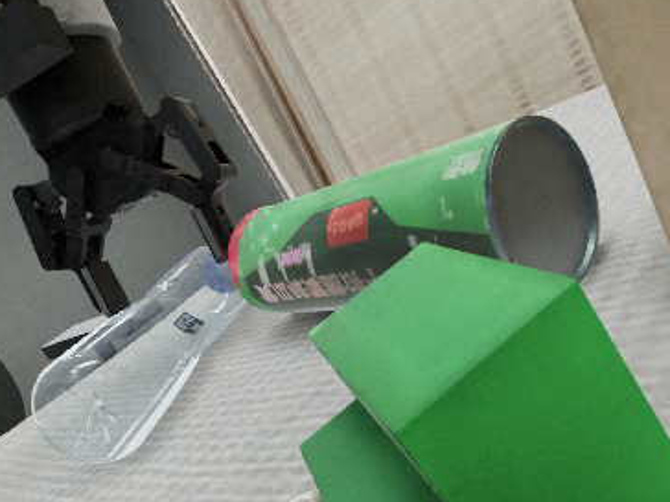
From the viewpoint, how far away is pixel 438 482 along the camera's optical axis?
9.1 centimetres

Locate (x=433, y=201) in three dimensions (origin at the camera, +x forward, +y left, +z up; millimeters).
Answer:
(228, -37, 18)

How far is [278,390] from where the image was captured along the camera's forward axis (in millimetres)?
285

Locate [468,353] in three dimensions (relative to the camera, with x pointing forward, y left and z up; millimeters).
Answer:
(94, -21, -16)

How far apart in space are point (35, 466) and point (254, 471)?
0.692 ft

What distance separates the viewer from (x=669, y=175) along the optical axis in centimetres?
16.7

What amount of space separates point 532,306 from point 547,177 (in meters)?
0.15

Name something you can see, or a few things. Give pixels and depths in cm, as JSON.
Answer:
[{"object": "green box", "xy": [551, 495], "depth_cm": 9.6}, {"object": "clear water bottle", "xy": [129, 396], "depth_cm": 28.9}]

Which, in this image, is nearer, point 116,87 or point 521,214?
point 521,214

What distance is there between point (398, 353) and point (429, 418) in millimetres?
21

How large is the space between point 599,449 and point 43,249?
402 mm

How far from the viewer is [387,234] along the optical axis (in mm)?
249

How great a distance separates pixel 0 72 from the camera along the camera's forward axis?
332 mm

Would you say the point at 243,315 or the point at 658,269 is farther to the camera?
the point at 243,315

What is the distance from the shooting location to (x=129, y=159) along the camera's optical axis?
15.24 inches

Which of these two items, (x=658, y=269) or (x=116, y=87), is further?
(x=116, y=87)

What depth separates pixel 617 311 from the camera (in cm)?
20.0

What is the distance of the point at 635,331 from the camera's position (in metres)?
0.18
